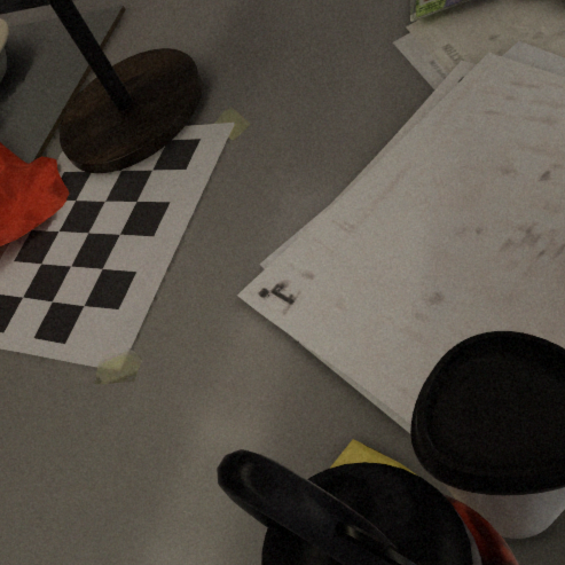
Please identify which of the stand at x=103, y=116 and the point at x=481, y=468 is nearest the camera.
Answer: The point at x=481, y=468.
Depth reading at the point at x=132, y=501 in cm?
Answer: Around 39.7cm.
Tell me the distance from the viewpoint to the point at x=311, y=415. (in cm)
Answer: Around 39.6cm.
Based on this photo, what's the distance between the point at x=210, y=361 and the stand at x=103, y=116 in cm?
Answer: Around 35.4cm.
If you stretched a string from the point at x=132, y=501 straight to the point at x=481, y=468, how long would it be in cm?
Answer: Around 26.4cm.
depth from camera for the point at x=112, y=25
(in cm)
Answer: Around 80.7cm.
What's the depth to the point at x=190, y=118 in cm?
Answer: Around 64.3cm.
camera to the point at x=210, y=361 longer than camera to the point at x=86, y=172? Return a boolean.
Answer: False
